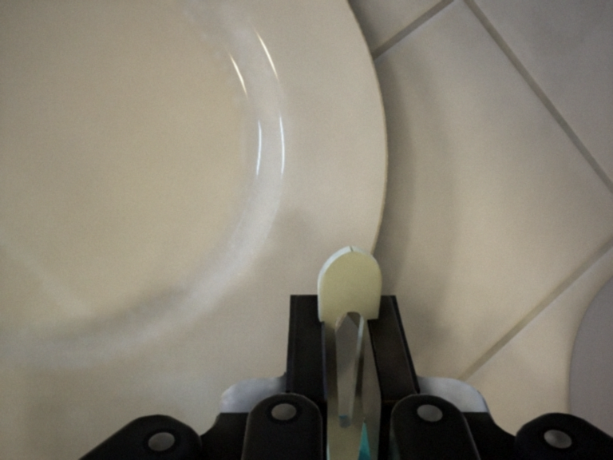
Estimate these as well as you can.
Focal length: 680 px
From the lens, the point at (235,124) is about 9.0 inches away.
Looking through the camera, the point at (512,101) is about 10.2 inches away.
The distance between the lens and the point at (59,403) is 7.8 inches.
The distance separating the point at (41,259) and the point at (117,73) is roughly 2.6 inches.
From the point at (544,255) to the point at (235,124) it is 4.9 inches.
The depth of the point at (544,255) is 10.0 inches.
The point at (457,343) has a depth from the camera of 9.6 inches.
